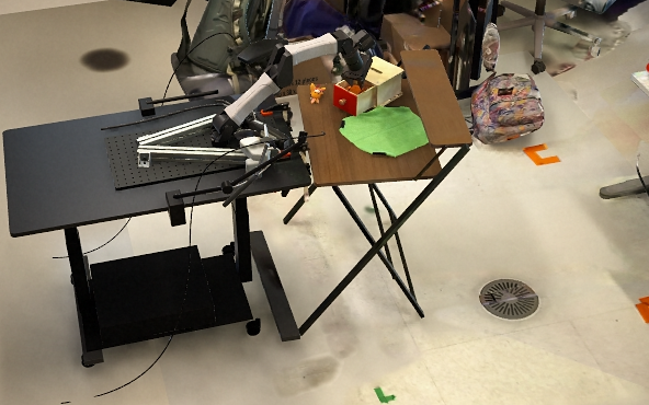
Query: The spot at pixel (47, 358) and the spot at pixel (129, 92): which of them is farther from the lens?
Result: the spot at pixel (129, 92)
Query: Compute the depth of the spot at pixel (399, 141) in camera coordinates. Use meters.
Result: 3.77 meters
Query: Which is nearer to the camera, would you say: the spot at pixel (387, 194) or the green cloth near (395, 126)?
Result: the green cloth near (395, 126)
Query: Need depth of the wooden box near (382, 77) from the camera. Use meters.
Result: 3.91 meters
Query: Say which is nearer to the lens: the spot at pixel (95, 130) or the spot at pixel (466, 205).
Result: the spot at pixel (95, 130)
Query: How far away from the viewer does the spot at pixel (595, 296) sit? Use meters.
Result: 4.18 meters
